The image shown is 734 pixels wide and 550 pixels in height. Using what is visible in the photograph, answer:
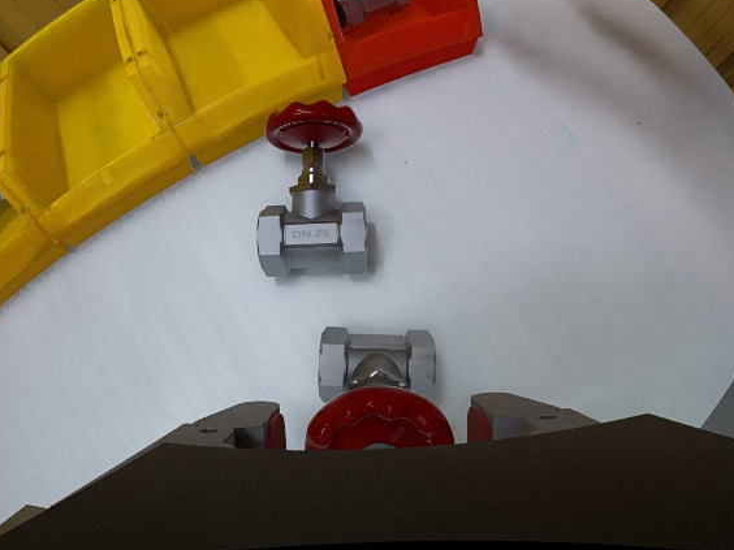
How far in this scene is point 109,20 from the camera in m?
0.245

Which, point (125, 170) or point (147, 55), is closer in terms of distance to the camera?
point (147, 55)

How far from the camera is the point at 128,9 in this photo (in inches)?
8.22

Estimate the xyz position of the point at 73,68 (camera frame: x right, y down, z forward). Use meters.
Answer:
(-0.262, -0.187, 0.261)

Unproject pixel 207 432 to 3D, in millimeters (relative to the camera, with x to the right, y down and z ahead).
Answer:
(-50, 49, 113)

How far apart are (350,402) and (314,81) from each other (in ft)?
0.691

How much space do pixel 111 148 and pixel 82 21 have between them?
0.120 meters

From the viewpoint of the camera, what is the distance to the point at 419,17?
0.301 metres

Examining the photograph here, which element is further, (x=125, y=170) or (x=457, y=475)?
(x=125, y=170)

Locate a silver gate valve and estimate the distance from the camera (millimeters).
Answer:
(320, 229), 223 millimeters

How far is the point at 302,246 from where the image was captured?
0.223m

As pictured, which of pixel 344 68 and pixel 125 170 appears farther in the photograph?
pixel 344 68

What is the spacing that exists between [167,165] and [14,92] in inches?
6.48

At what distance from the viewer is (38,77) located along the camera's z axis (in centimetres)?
24.2

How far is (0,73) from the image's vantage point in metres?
0.203

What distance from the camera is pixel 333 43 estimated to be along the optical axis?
240 mm

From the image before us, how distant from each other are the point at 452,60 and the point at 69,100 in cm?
34.9

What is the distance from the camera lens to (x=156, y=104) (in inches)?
8.43

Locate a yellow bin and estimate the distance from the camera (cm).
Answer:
(116,142), 27.0 cm
